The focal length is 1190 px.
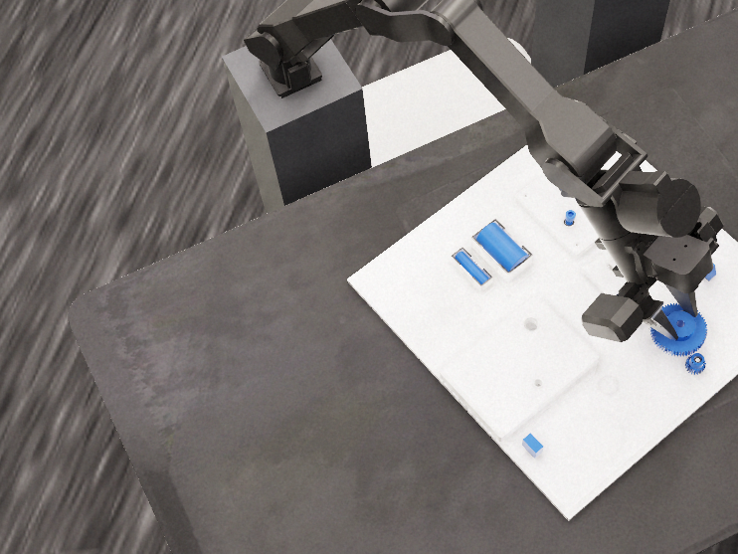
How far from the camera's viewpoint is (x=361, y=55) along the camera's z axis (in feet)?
8.236

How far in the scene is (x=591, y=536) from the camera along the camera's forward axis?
1.266 metres

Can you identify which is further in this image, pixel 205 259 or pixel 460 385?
pixel 205 259

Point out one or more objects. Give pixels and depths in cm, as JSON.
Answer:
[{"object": "thick blue cylinder", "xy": [498, 247], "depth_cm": 139.3}]

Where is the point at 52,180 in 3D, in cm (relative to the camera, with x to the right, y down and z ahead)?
(-63.7, -19.4, 241.6)

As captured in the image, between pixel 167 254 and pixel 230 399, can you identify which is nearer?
pixel 230 399

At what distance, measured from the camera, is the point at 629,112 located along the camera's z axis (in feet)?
4.959

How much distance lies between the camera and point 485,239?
140.2 centimetres

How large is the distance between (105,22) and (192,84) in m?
0.263

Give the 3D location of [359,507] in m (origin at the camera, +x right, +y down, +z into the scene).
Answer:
(-0.010, 0.252, 1.298)

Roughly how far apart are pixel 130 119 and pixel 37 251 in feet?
1.118

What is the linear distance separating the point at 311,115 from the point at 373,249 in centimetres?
22.1

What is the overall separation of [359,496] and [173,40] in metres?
1.517

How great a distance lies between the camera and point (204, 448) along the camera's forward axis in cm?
134.2

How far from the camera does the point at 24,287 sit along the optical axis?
90.81 inches

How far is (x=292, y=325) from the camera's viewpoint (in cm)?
140.5

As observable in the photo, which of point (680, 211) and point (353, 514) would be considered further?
point (353, 514)

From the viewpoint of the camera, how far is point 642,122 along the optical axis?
4.932 feet
